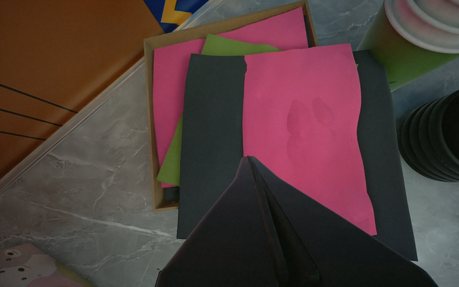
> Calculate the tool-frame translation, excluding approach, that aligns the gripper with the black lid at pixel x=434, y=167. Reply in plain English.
It's 19.4 cm right and 5.7 cm down.
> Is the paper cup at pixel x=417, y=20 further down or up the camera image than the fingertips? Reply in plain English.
In the camera image, the paper cup at pixel x=417, y=20 appears further up.
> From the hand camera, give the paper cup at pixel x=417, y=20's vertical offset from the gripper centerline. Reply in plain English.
Target offset 6.9 cm up.
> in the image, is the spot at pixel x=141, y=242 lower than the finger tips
Yes.
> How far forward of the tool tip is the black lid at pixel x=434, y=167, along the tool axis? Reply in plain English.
7.2 cm ahead.
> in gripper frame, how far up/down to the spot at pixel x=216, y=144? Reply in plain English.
The gripper should go 3.7 cm down.
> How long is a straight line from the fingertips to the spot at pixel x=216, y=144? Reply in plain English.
9.6 cm from the fingertips.
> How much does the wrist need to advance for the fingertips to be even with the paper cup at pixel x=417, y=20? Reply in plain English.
About 7.9 cm along the axis.
